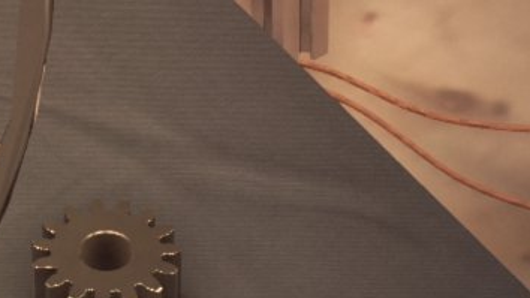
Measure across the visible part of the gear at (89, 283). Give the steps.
True span ≈ 4.1 cm
Edge pixels: (33, 283), (180, 283)
Apparent span = 180 - 33 = 147 px
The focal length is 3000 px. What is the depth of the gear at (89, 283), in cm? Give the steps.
Distance = focal length × true span / apparent span = 3000 × 4.1 / 147 = 83.7 cm
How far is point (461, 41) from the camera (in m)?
2.296
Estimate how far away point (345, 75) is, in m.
2.268
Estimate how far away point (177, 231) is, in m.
0.880
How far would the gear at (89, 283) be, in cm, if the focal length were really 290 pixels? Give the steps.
Distance = focal length × true span / apparent span = 290 × 4.1 / 147 = 8.1 cm
